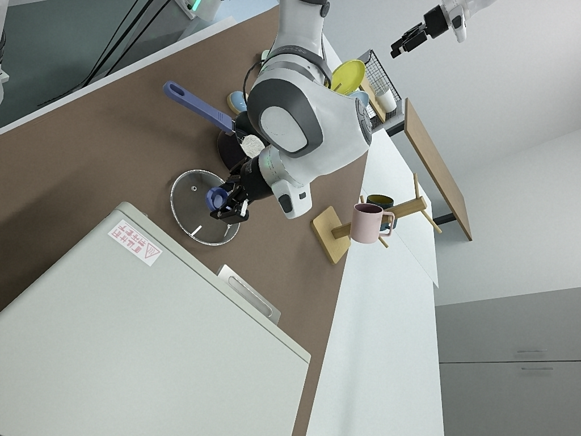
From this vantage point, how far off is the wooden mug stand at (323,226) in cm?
94.8 centimeters.
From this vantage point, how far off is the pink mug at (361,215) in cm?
80.5 centimeters.
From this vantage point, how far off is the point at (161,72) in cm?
67.9 centimeters.
